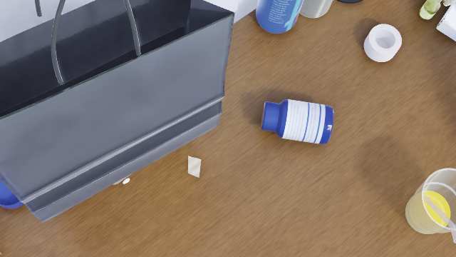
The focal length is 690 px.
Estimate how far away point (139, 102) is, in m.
0.671
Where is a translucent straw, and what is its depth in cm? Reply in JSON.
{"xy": [451, 226], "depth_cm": 89.7}
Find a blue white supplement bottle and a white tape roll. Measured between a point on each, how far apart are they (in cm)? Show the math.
Blue white supplement bottle: pixel (320, 123), depth ≈ 98.6 cm
White tape roll: pixel (384, 49), depth ≈ 106.2 cm
Gap across the image ≈ 15.8 cm
Depth gap = 106.2 − 98.6 = 7.6 cm
Straight-line distance = √(gap across the image² + depth gap²) = √(15.8² + 7.6²) = 17.5 cm
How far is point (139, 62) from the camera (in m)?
0.587
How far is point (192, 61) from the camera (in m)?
0.649
